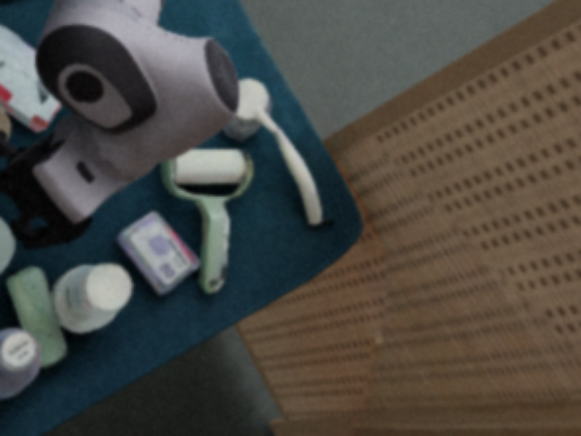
Prompt: Which sits further from the lens, pixel x=578, y=138 or pixel x=126, y=116?
Options: pixel x=126, y=116 | pixel x=578, y=138
Response: pixel x=578, y=138

Prompt: What is the distance between the camera and pixel x=446, y=160?
Options: 1.059 metres | 0.539 metres
Response: 1.059 metres

Prompt: Next, the distance between pixel x=181, y=183 and pixel x=446, y=160.
Options: 0.343 metres | 0.712 metres | 0.165 metres
Response: 0.343 metres

Prompt: How far back from the lens is pixel x=501, y=226?
Options: 1.051 metres | 4.389 metres | 2.147 metres
Response: 1.051 metres

Prompt: how far away is pixel x=181, y=183 from the camera in this shot
Options: 1.034 metres | 1.885 metres | 0.567 metres | 3.435 metres
Response: 1.034 metres

Prompt: What distance is there between pixel x=391, y=205 and pixel x=279, y=114?
Options: 0.436 metres | 0.210 metres
Response: 0.210 metres

Prompt: At what distance from the camera does pixel x=391, y=205 appear?
Options: 0.756 metres | 1.189 metres | 0.481 metres | 0.306 metres
Response: 1.189 metres

Prompt: Can you tell how far pixel x=279, y=114 is from the camera?
Options: 1.136 metres | 2.149 metres
Response: 1.136 metres

